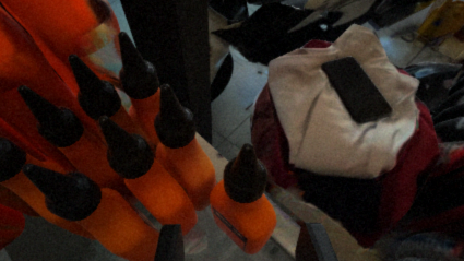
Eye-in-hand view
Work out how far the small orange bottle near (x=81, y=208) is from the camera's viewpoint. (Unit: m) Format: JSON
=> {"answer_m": 0.138}
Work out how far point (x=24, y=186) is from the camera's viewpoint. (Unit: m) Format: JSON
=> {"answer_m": 0.168}
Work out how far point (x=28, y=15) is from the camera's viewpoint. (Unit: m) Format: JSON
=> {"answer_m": 0.166}
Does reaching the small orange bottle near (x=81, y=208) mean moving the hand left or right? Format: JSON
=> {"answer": "left"}
